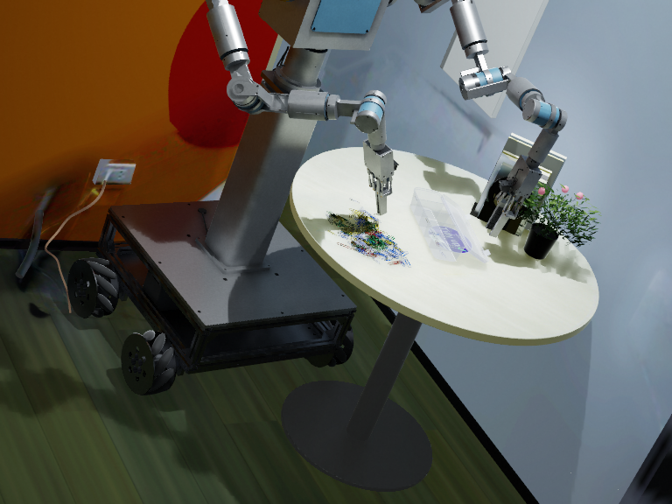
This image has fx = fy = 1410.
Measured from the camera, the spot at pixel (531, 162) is 3.70 m away.
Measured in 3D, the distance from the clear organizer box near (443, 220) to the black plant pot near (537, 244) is 0.28 m.
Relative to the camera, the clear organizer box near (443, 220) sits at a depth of 3.85 m.
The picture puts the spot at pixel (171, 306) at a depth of 4.14 m.
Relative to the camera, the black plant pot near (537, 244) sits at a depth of 3.89 m.
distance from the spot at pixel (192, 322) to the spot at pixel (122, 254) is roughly 0.52 m
